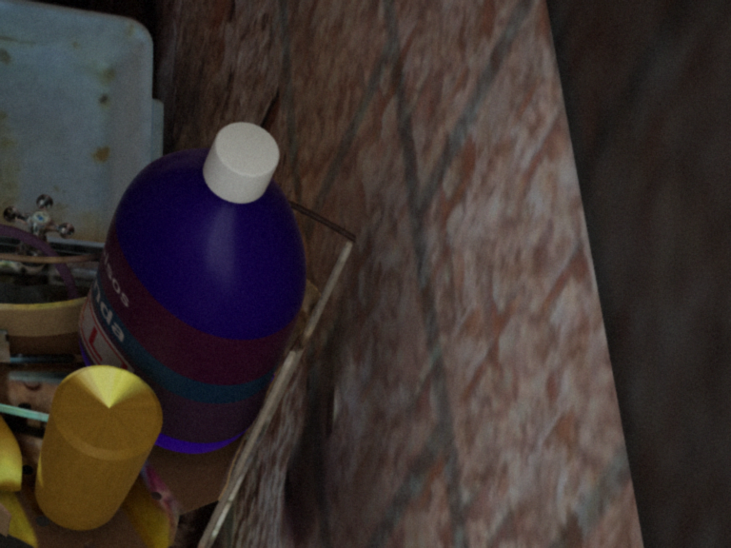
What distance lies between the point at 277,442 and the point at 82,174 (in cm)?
58.0

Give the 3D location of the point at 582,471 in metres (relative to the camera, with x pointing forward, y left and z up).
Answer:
(1.006, -0.097, -0.089)

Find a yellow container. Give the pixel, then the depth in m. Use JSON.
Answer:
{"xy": [79, 476], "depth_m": 1.237}

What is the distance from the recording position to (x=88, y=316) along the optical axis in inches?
51.56

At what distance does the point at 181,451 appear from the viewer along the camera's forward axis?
1333 millimetres

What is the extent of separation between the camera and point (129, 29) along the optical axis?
202.4 centimetres

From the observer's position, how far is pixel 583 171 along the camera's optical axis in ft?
3.398

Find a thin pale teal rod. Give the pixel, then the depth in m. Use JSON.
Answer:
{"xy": [29, 413], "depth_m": 1.325}

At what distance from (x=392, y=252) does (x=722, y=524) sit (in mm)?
487

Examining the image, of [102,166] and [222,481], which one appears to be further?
[102,166]

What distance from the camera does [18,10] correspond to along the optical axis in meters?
1.995

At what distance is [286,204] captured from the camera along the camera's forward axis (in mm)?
1235

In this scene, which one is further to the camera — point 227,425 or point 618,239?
point 227,425

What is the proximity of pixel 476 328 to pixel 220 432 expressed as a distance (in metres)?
0.220

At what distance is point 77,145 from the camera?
6.625 feet

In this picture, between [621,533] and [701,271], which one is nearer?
[701,271]

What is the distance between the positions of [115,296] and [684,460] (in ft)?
1.518

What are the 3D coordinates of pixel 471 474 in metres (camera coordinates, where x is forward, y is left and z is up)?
(1.139, -0.054, -0.102)

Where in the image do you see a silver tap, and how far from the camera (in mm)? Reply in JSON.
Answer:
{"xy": [36, 222], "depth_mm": 1641}

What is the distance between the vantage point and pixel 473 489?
3.720ft
